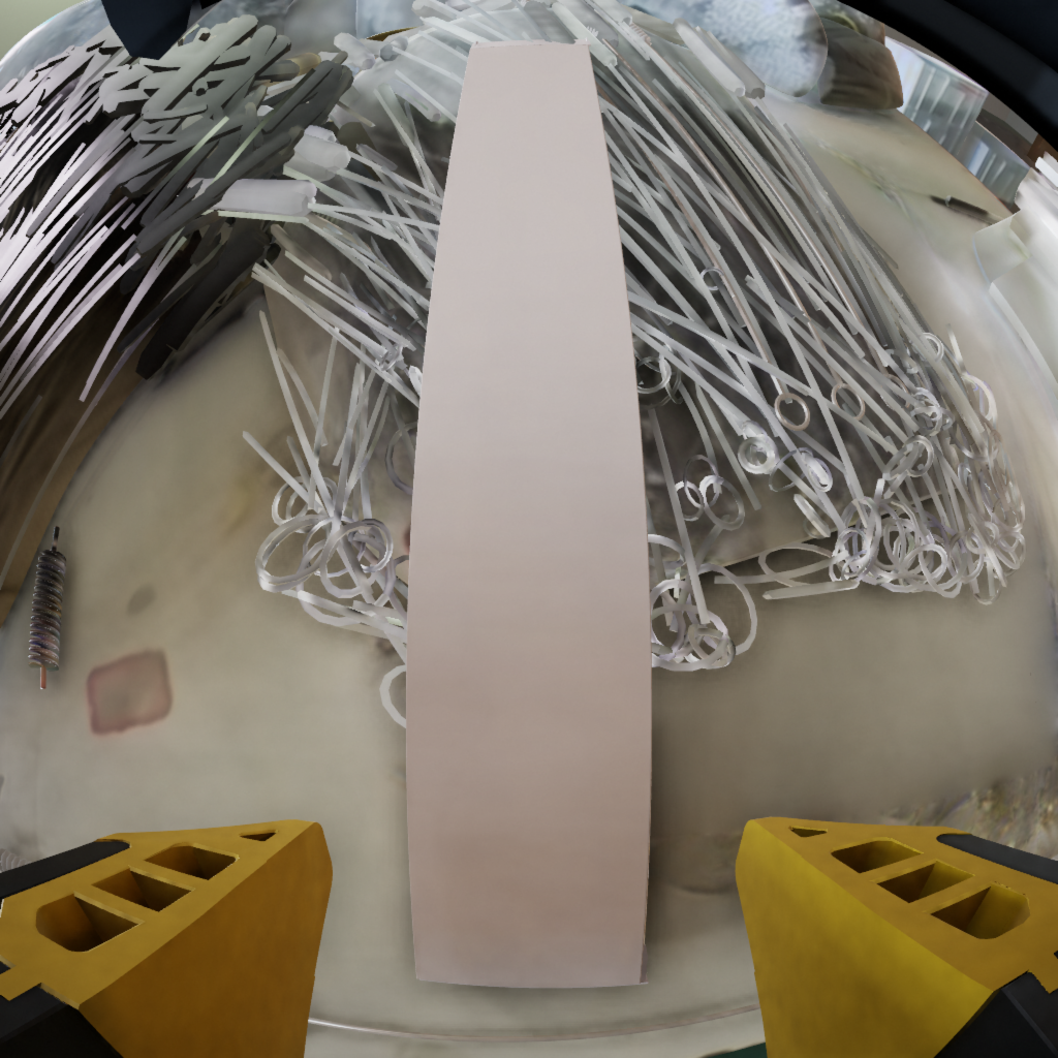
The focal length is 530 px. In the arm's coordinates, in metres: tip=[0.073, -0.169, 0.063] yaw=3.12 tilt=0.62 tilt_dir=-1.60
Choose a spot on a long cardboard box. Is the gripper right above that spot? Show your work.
Long cardboard box: pixel (565, 750)
Going straight down, the gripper lands at: (533, 839)
Offset right in the image ~ 0.007 m
Offset up in the image ~ 0.019 m
Image right, in the arm's axes = (cos(yaw), sin(yaw)) = (cos(3.12), sin(3.12)) = (-1.000, 0.022)
Image up, in the arm's axes = (-sin(yaw), cos(yaw)) = (-0.022, -1.000)
Move = offset right * image right + offset up * image up = 0.007 * (-1.000, 0.022) + 0.019 * (-0.022, -1.000) = (-0.007, -0.019) m
Target = tip + move = (0.073, -0.169) + (-0.007, -0.019) = (0.066, -0.188) m
Length of the move = sqrt((-0.007)**2 + (-0.019)**2) = 0.02025 m
Lined up (within 0.02 m)? 0.02025 >= 0.02, so no
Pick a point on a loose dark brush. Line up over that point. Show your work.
Loose dark brush: pixel (57, 562)
Going straight down, the gripper lands at: (533, 839)
Offset right in the image ~ -0.166 m
Offset up in the image ~ 0.063 m
Image right, in the arm's axes = (cos(yaw), sin(yaw)) = (cos(3.12), sin(3.12)) = (-1.000, 0.022)
Image up, in the arm's axes = (-sin(yaw), cos(yaw)) = (-0.022, -1.000)
Move = offset right * image right + offset up * image up = -0.166 * (-1.000, 0.022) + 0.063 * (-0.022, -1.000) = (0.165, -0.067) m
Target = tip + move = (0.073, -0.169) + (0.165, -0.067) = (0.238, -0.236) m
Length of the move = sqrt(0.165**2 + (-0.067)**2) = 0.178 m
Lined up already (within 0.02 m)? 0.178 >= 0.02, so no
